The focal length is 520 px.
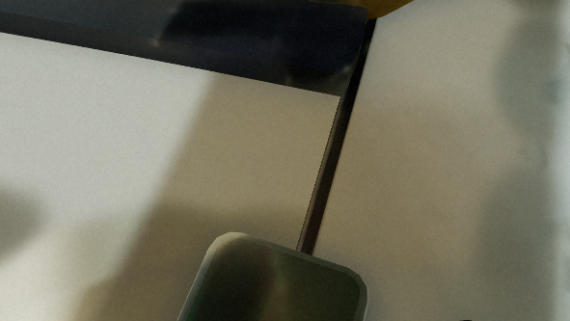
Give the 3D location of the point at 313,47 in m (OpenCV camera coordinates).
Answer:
(0.011, -0.042, 0.196)

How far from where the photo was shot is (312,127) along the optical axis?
0.629 feet

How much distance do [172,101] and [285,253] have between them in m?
0.080

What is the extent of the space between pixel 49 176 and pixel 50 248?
0.027 meters

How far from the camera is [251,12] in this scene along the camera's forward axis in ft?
0.671

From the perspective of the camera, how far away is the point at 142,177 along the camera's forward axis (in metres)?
0.178

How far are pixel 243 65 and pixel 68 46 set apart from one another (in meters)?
0.074

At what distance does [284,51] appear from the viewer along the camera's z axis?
19.4cm

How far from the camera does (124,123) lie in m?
0.189

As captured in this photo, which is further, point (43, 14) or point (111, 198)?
point (43, 14)

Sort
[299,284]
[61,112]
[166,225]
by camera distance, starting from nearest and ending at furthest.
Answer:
[299,284]
[166,225]
[61,112]

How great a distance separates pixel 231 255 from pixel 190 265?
0.067ft

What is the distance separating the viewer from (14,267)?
15.9 centimetres

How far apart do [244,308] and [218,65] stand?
9.8cm

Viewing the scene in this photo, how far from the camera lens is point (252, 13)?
0.204 m

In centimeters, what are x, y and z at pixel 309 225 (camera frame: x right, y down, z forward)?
(0.8, 2.1, 17.1)

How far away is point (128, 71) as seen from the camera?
0.665ft

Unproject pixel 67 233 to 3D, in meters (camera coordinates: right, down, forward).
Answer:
(-0.071, 0.024, 0.166)

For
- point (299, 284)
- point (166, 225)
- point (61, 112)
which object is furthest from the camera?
point (61, 112)

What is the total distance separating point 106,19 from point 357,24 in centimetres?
9.8

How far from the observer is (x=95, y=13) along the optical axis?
0.661ft

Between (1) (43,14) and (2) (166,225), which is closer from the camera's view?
(2) (166,225)

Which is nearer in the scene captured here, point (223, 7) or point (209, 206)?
point (209, 206)
